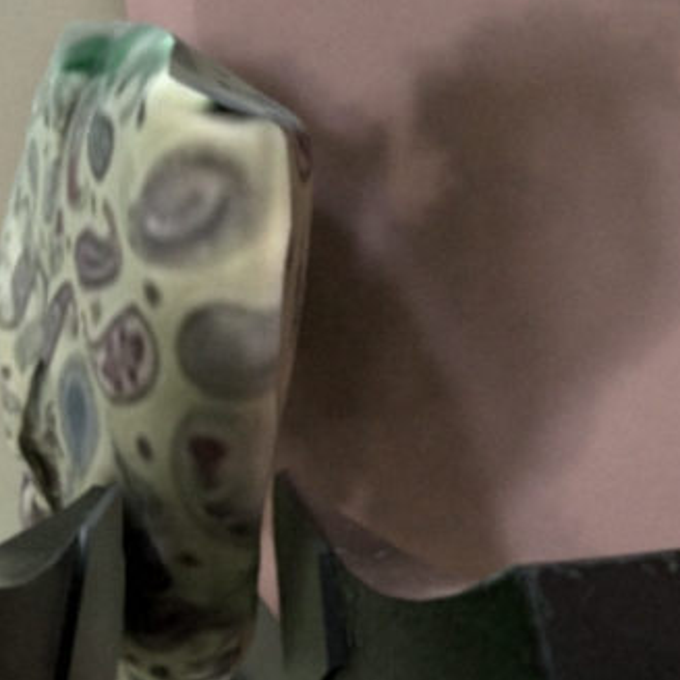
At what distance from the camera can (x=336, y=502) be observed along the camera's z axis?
0.709 feet

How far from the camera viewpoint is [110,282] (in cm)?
10.0

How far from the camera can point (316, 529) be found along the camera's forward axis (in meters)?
0.096

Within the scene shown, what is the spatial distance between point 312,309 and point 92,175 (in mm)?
108

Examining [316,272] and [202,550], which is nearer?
[202,550]

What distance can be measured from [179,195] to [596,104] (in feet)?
0.263

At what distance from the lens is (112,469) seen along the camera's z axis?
10.9 cm

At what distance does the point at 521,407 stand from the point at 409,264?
4.9cm

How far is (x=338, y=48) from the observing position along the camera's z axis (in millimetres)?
149

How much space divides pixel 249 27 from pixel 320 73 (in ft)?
0.145

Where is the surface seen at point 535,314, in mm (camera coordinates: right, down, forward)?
(45, -7, 122)

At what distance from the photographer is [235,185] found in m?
0.076

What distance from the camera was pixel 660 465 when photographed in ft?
0.329

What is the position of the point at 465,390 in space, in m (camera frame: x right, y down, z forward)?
(0.034, 0.012, 0.146)

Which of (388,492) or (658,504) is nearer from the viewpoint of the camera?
(658,504)

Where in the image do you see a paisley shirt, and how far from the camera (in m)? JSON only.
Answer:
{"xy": [197, 272], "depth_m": 0.080}

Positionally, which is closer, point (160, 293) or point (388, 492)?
point (160, 293)

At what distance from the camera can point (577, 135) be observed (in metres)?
0.101
